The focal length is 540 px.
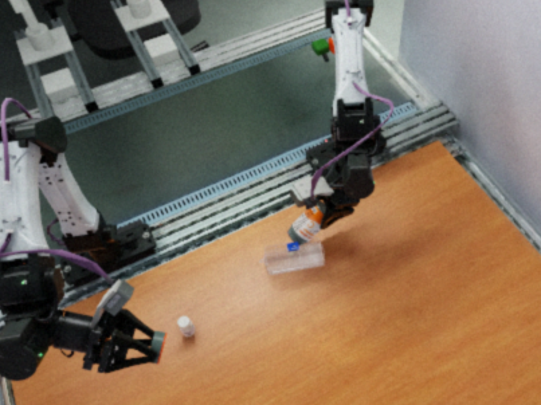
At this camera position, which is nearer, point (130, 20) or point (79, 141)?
point (79, 141)

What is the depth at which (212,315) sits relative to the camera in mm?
1155

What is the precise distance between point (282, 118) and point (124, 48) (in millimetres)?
967

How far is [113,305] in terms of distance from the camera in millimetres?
848

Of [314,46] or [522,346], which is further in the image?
[314,46]

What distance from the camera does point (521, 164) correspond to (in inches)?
47.76

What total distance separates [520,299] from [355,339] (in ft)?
1.19

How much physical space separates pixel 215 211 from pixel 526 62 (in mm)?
764

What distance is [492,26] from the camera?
112.1cm

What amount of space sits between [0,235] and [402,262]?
2.528 feet

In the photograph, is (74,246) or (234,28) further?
(234,28)

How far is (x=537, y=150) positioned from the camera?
113.9 centimetres

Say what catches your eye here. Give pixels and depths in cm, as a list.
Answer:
- clear plastic pill case (281, 252): 113.1 cm

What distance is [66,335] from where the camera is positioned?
0.85 m

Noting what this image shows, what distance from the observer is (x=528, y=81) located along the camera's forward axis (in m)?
1.08

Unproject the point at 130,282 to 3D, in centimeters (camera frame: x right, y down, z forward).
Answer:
(-30.4, 17.5, 122.2)

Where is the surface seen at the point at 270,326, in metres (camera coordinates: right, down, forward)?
(0.002, 0.258, 1.126)

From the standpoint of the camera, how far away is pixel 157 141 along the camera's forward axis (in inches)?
57.37
